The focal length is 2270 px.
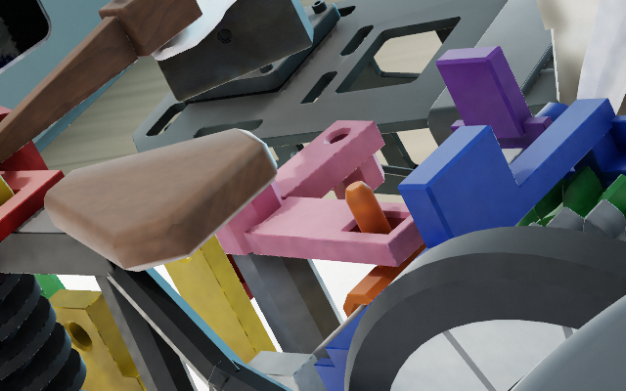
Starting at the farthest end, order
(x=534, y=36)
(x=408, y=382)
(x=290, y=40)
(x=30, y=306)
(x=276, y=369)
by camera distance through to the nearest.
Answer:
(x=534, y=36), (x=290, y=40), (x=30, y=306), (x=276, y=369), (x=408, y=382)

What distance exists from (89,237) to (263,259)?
0.125 m

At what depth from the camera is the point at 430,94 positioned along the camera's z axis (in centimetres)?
117.4

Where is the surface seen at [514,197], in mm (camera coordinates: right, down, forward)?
(54, 1, 612)

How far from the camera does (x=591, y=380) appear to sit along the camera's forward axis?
30.4 cm

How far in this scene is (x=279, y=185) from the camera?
69.2 cm

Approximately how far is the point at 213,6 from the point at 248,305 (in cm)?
13.8

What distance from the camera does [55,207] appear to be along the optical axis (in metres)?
0.586

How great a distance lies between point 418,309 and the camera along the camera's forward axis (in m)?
0.511

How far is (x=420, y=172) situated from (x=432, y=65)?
23.85 inches

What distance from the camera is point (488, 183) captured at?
605 mm

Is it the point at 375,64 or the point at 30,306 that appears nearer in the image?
the point at 30,306

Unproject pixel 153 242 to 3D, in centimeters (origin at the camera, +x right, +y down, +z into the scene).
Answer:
(-3.8, 1.1, 54.2)

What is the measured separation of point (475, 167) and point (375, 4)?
2.338ft

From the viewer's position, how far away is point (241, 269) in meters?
0.688

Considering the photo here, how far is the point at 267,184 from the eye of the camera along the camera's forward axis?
22.08 inches

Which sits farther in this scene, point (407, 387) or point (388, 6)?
point (388, 6)
